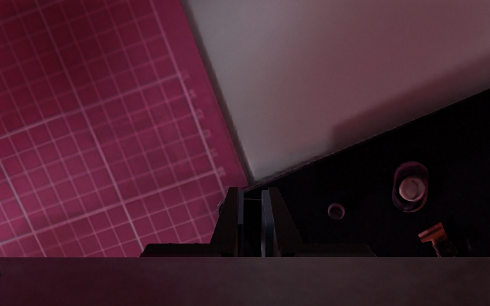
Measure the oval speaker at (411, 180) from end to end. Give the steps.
Actual size ≈ 2.6 cm
Endpoints: (408, 212), (413, 161)
Size in the image = sqrt((413 - 408)^2 + (212 - 161)^2) = 51 px
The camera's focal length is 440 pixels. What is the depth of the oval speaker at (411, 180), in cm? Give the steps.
Distance = focal length * actual size / size in the image = 440 * 2.6 / 51 = 22.4 cm
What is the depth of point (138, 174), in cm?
22.0
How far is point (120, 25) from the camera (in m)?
0.204
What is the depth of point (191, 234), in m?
0.226
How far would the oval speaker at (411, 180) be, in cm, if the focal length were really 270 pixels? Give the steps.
Distance = focal length * actual size / size in the image = 270 * 2.6 / 51 = 13.8 cm
